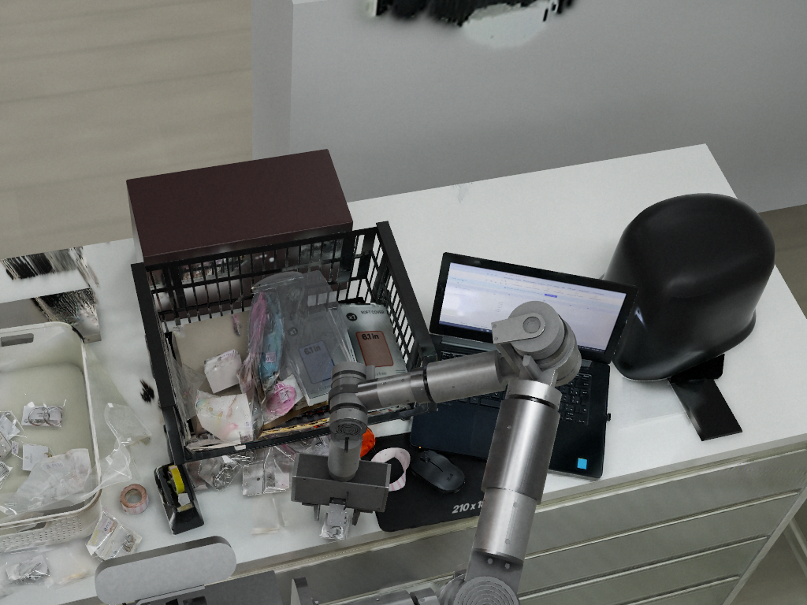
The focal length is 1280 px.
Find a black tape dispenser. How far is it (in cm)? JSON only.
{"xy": [175, 486], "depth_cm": 209.9}
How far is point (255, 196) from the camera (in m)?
2.292
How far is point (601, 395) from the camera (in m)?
2.324
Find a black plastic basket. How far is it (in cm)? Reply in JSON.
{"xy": [418, 322], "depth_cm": 209.3}
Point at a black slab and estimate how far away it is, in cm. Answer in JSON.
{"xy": [721, 420], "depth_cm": 232.6}
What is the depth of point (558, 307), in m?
2.261
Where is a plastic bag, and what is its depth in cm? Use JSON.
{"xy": [76, 481], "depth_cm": 195.8}
